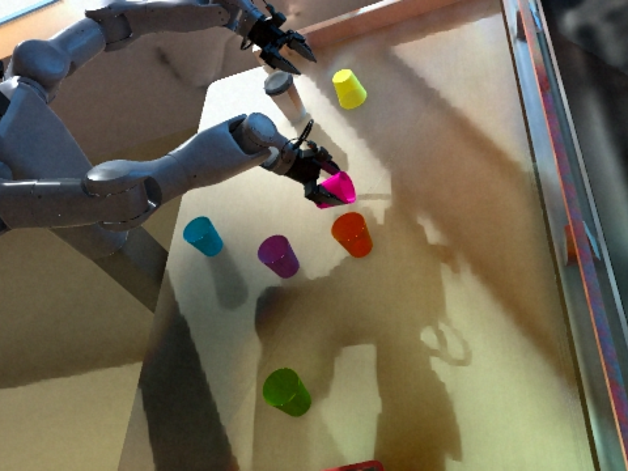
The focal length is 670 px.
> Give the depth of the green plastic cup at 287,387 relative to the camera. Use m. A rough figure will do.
It's about 1.3 m away.
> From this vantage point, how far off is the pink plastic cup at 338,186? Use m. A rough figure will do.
Approximately 1.5 m.
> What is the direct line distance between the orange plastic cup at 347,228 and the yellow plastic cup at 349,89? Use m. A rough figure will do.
About 0.5 m.
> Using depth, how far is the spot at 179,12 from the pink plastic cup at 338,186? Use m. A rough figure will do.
Roughly 0.6 m in a straight line.
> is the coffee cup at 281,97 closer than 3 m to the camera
Yes
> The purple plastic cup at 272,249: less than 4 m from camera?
Yes
